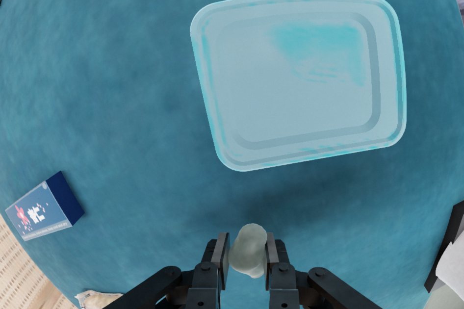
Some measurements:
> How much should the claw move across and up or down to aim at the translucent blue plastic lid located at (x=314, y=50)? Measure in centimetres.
4.5 cm to the right, 13.4 cm up
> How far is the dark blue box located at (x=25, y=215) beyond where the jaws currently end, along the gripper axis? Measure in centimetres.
approximately 1.5 cm
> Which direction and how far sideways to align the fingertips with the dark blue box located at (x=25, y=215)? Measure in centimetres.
27.0 cm to the left
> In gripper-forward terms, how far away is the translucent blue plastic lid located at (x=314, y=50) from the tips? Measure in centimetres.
approximately 1.4 cm
